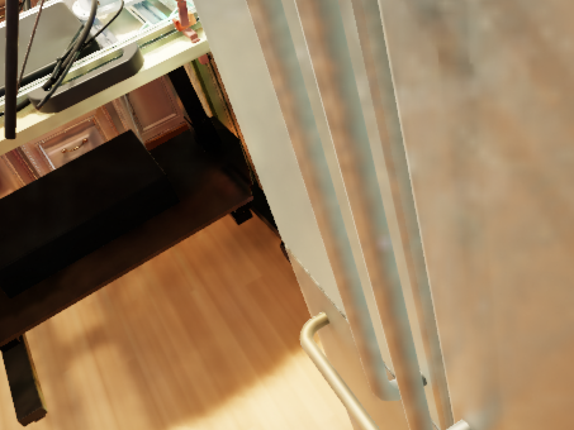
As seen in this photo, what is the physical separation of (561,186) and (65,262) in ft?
4.975

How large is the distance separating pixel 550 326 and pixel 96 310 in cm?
194.5

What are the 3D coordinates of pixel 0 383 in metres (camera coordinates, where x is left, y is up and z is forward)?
(0.888, -0.524, 2.026)

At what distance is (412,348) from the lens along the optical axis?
1.720 feet

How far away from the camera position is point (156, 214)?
1.717 meters

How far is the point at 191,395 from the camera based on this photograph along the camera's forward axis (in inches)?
70.90

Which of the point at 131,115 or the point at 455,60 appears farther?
the point at 131,115

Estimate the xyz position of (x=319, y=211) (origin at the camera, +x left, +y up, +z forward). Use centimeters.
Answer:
(-2.6, 0.2, 51.8)

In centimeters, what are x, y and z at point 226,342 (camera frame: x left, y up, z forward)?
(17.8, -37.3, 191.0)

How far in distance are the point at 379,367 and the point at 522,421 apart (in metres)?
0.170

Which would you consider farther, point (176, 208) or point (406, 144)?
point (176, 208)

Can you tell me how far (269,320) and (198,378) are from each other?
10.37 inches

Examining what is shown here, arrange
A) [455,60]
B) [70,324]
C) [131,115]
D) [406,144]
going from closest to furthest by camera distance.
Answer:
[455,60]
[406,144]
[70,324]
[131,115]

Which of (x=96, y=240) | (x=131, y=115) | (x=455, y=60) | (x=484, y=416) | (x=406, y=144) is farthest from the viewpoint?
(x=131, y=115)

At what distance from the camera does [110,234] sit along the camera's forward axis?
1681 millimetres

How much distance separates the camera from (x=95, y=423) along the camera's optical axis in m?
1.818

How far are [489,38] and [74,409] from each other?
72.19 inches

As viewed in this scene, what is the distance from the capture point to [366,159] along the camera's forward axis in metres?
0.399

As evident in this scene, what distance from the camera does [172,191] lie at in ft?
5.599

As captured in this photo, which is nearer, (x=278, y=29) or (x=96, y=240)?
(x=278, y=29)

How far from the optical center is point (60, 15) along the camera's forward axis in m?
1.586

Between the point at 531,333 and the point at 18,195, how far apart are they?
1655 mm

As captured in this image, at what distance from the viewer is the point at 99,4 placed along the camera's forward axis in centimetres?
148.5
